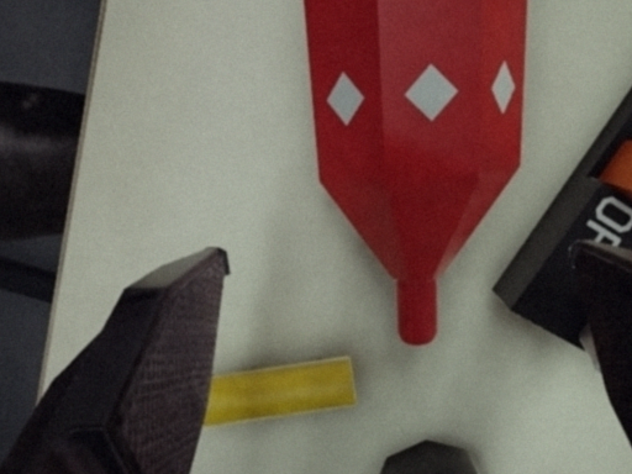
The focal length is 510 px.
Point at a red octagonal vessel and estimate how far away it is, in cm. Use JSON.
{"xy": [396, 153], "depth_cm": 11.8}
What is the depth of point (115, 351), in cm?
6.5
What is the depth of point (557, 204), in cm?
17.4
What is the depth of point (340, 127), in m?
0.124
